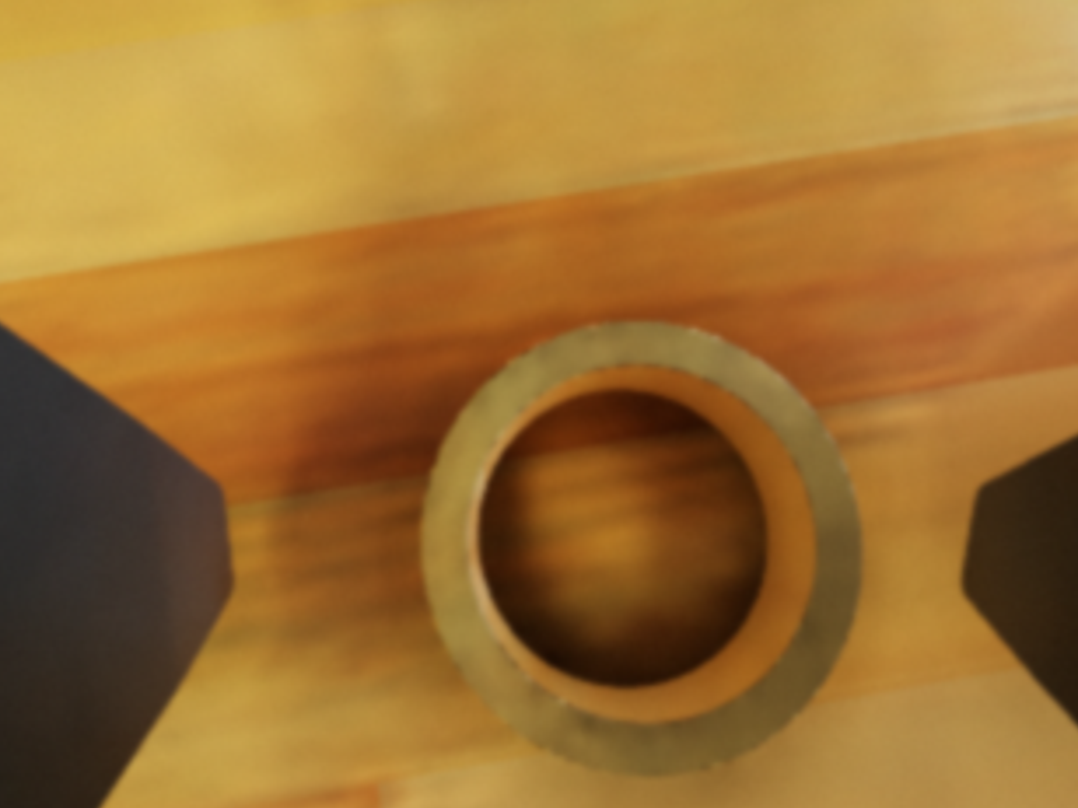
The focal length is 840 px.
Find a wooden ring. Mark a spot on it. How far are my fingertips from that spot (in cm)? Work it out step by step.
Where the fingertips would meet: pixel (598, 534), depth: about 8.1 cm
Wooden ring: pixel (729, 390), depth: about 8.0 cm
Forward = object depth - fingertip depth = 8.0 - 8.1 = -0.1 cm
Right of the fingertips: about 1.2 cm
Down from the fingertips: about -1.4 cm
Distance = sqrt(forward^2 + right^2 + down^2) = sqrt((-0.1)^2 + 1.2^2 + (-1.4)^2) = 1.8 cm
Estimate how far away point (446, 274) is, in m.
0.099
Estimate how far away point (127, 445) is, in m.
0.061
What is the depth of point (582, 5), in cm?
10.7
